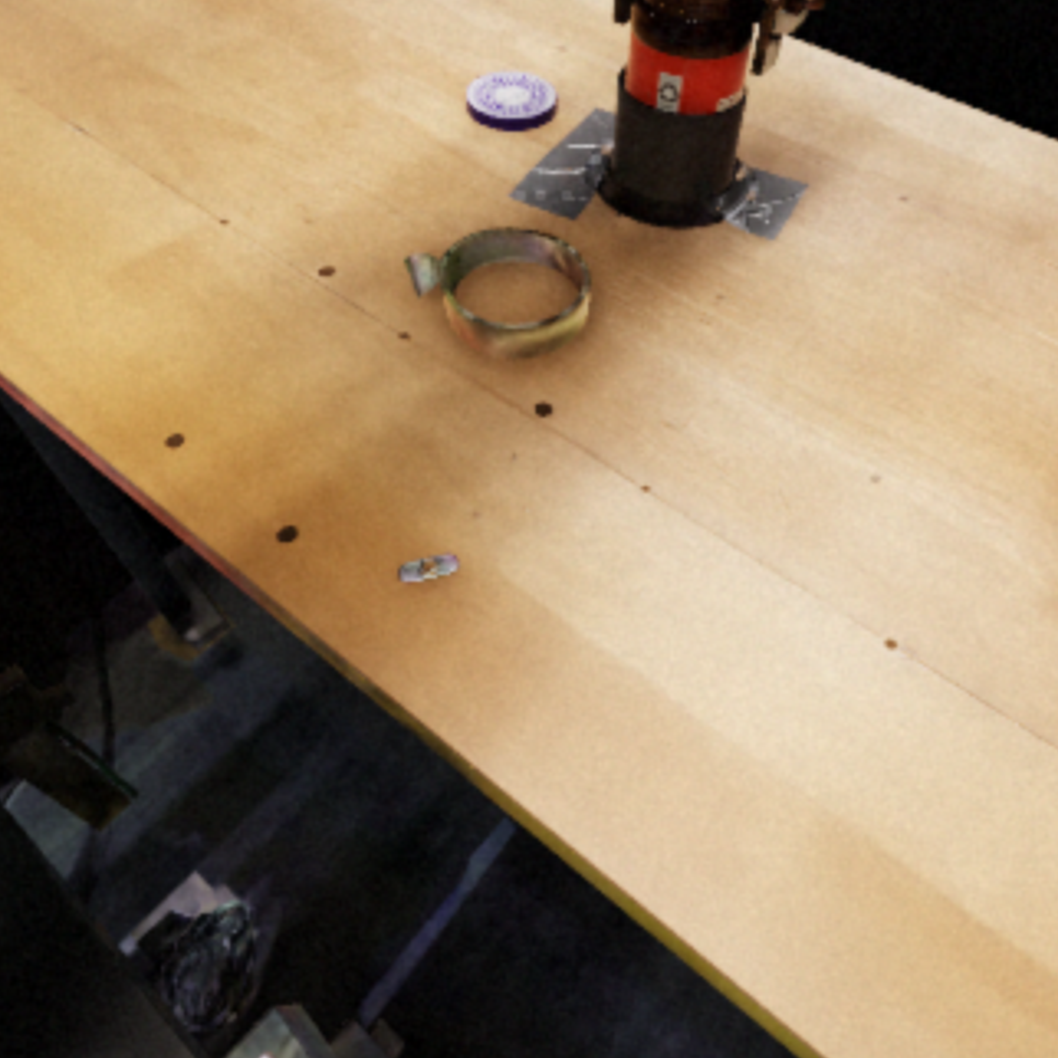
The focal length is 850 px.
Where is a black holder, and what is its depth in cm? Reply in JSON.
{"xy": [685, 172], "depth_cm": 51.6}
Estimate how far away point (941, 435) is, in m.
0.44
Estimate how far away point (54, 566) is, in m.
1.13
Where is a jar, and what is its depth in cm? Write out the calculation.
Location: (708, 24)
Endpoints: (631, 23), (752, 34)
Size in pixels = √((752 - 631)² + (34 - 23)²) = 121 px
Actual size ≈ 6.7 cm
Distance from the camera = focal length × actual size / size in pixels = 850 × 6.7 / 121 = 47.1 cm
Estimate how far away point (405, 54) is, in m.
0.64
